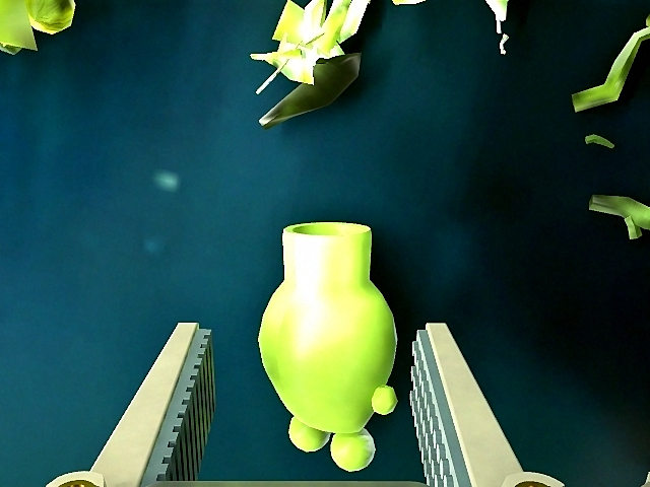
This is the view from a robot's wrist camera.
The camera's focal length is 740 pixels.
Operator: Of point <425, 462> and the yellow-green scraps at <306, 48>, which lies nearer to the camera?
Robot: point <425, 462>
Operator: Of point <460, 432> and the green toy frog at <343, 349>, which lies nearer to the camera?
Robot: point <460, 432>
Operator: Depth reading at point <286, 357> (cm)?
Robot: about 16.3 centimeters
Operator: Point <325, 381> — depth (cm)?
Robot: about 16.2 centimeters
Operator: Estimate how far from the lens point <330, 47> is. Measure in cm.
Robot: about 16.1 centimeters
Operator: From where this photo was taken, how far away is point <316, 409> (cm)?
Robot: about 16.7 centimeters
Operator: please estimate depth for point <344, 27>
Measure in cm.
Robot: about 16.1 centimeters
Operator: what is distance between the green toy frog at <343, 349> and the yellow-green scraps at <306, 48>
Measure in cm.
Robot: about 6.6 centimeters
